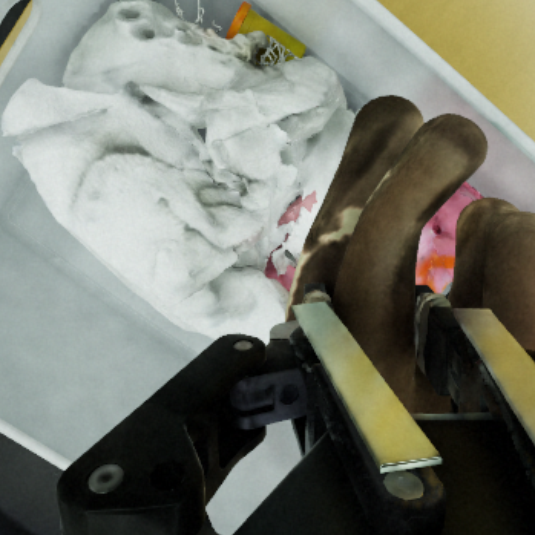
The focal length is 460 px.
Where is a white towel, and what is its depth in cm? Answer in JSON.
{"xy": [193, 193], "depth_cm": 29.9}
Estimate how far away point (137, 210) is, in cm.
28.0
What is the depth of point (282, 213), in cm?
36.4
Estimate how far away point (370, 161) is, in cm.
16.8
